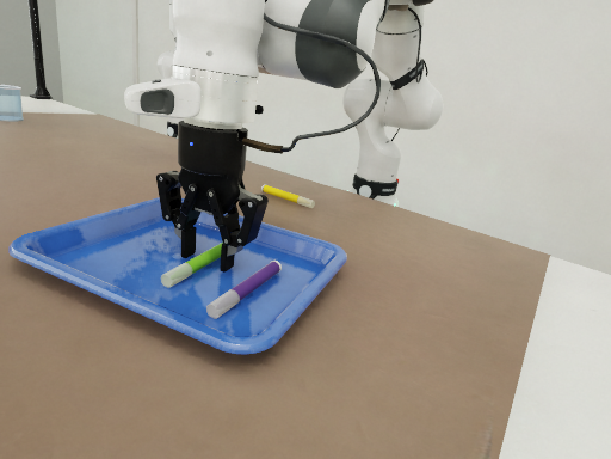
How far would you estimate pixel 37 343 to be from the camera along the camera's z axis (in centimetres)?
31.5

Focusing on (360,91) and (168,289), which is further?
(360,91)

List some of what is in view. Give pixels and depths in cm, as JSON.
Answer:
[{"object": "yellow pen", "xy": [285, 194], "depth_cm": 78.5}, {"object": "purple pen", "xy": [258, 281], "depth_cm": 43.1}, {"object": "green pen", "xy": [201, 263], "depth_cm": 45.3}]

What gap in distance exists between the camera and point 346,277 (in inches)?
19.90

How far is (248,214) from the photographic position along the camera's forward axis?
1.364ft

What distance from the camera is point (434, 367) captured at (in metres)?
0.360

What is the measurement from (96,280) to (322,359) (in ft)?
0.751

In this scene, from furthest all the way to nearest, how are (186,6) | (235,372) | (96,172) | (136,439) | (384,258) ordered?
(96,172) → (384,258) → (186,6) → (235,372) → (136,439)

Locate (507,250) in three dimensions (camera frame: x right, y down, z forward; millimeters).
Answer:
(377, 39, 702)

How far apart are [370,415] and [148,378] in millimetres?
177

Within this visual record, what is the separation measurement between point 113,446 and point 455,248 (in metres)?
0.591

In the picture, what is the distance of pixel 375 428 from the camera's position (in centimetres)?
28.5

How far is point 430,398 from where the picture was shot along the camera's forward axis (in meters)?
0.322

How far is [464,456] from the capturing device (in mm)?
274

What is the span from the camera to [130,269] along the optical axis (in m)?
0.439

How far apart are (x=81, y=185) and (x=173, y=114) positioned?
433 millimetres

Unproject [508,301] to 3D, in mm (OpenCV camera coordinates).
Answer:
(275, 98, 510)

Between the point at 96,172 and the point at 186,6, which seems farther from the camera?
the point at 96,172
